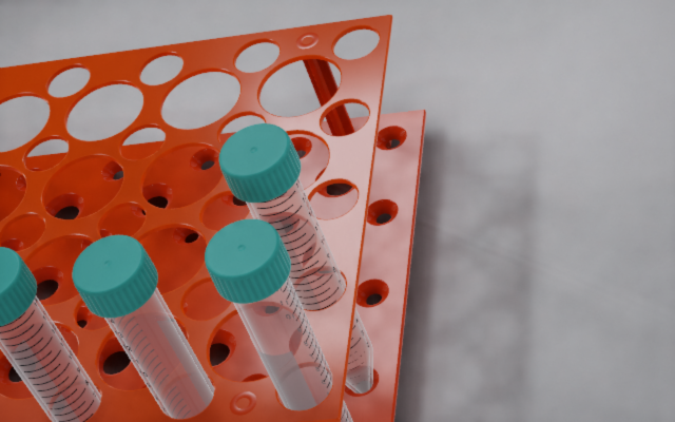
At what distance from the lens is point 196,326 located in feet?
1.683

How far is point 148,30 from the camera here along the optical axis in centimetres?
71.3

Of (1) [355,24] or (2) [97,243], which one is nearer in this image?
(2) [97,243]

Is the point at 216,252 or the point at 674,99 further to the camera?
the point at 674,99

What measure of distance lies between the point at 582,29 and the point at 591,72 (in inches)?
0.97

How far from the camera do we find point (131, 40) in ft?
2.335

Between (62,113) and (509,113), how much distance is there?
16.3 cm

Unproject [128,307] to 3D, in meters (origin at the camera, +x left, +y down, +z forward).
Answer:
(0.056, 0.026, 0.451)

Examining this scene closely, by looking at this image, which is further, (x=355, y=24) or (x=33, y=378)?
(x=355, y=24)

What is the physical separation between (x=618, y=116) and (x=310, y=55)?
114 millimetres

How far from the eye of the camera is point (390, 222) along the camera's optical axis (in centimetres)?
58.7

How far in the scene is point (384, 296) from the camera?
1.857 feet

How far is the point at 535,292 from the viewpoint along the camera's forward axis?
0.561m

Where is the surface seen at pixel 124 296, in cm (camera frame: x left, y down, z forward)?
(5.7, 2.3, 44.8)

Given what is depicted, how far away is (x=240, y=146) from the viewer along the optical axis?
0.469m

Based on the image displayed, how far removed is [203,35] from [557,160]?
7.02 inches

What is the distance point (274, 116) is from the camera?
56.7 centimetres
